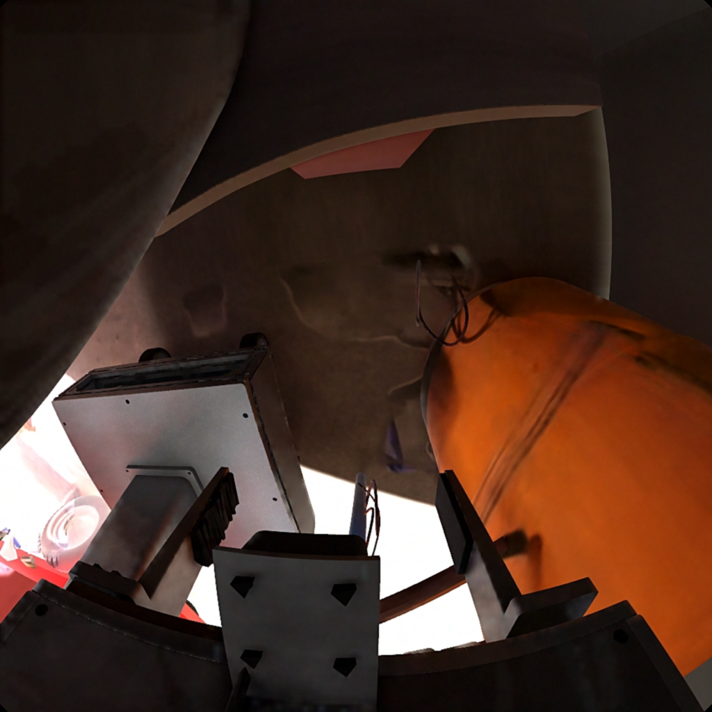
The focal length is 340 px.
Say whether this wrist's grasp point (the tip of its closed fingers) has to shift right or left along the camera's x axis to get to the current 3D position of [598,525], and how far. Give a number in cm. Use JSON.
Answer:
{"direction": "right", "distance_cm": 23.4}

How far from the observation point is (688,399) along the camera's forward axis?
239mm

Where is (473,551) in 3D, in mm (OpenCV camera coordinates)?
(41, 69, 102)

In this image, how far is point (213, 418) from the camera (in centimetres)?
55.4

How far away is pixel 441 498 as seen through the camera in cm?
14.1

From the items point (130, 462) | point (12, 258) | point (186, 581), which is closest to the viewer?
point (12, 258)

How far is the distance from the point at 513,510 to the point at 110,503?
0.901 metres

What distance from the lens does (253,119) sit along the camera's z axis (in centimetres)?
14.7

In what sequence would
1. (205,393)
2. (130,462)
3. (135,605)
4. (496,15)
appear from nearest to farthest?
(135,605)
(496,15)
(205,393)
(130,462)

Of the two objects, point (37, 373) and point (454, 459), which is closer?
point (37, 373)

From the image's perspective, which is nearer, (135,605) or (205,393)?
(135,605)

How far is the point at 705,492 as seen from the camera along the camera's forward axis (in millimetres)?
162

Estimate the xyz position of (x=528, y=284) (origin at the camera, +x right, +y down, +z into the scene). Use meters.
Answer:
(0.391, -0.164, 0.702)

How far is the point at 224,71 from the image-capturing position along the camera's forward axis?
0.112 metres

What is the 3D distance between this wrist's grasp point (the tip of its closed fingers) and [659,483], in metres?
0.291

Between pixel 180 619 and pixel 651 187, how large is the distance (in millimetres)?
1089

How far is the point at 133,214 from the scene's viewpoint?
0.075 m

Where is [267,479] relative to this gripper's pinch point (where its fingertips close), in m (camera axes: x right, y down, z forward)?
(-0.158, 0.170, 0.455)

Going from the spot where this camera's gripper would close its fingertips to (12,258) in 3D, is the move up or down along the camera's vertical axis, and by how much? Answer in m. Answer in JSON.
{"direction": "up", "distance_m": 0.078}

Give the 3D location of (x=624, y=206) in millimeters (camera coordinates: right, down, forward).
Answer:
(777, -432, 715)

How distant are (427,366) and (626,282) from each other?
67.7cm

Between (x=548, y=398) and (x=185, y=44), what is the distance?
1.559 ft

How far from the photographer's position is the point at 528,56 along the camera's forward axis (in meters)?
0.127

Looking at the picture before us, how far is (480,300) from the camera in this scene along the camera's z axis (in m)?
0.753

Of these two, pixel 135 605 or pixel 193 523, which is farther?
pixel 193 523

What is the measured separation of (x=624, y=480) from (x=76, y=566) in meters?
0.385

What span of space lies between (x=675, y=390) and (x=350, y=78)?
415 millimetres
